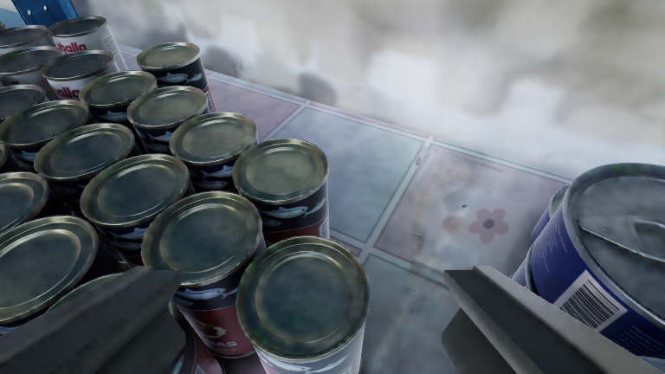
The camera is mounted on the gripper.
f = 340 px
(1) So is pixel x=627, y=250 further from the camera than 30 cm, would you say?
Solution: No
(2) farther from camera: the sardine can @ x=309, y=287 than pixel x=284, y=207?
Solution: No
(3) distance from camera to pixel x=452, y=342? Use cm. Tell me briefly.
Solution: The camera is 8.0 cm from pixel x=452, y=342.
